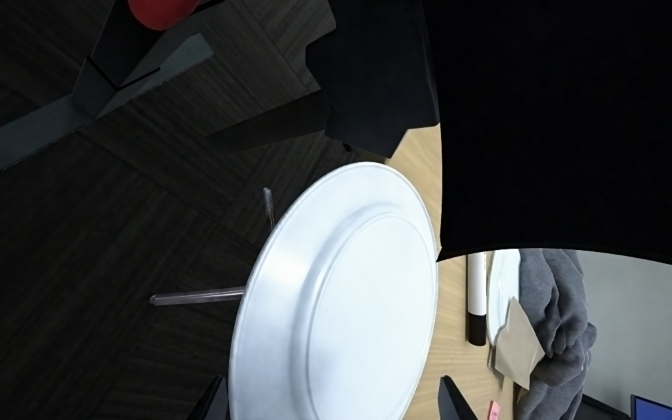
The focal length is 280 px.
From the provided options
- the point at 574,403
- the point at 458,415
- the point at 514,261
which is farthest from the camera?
the point at 574,403

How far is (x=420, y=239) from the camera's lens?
197 mm

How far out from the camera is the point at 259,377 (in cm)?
11.3

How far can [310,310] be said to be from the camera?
12.3cm

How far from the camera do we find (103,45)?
0.350 m

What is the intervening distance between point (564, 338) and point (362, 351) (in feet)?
1.557

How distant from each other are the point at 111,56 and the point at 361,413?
47.8 cm

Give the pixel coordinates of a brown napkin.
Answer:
[527,348]

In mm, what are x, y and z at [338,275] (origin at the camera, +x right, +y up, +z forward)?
(1, -32, 134)

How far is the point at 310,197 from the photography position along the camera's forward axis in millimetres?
133

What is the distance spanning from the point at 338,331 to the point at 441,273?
0.157 metres

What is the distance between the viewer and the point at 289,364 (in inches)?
4.70

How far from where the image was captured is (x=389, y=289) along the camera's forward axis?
0.168 metres

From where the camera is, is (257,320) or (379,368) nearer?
(257,320)

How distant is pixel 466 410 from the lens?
8.2cm

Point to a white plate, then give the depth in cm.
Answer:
(308, 304), 12.2 cm

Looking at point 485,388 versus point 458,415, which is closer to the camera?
point 458,415

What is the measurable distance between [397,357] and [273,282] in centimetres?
10.9

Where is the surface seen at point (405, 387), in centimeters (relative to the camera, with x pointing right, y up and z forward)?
(4.6, -11.9, 18.6)

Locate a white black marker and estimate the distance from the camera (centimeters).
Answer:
(477,302), 30.0 centimeters
